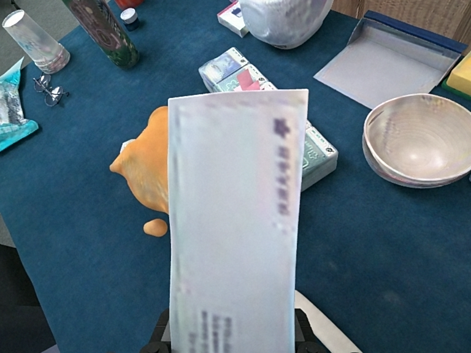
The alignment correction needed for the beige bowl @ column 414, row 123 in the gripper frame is 9 in right and 5 in up.
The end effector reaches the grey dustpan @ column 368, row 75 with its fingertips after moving 8 in right, 8 in up and 12 in forward.
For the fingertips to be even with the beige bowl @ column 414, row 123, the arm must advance 9 in.
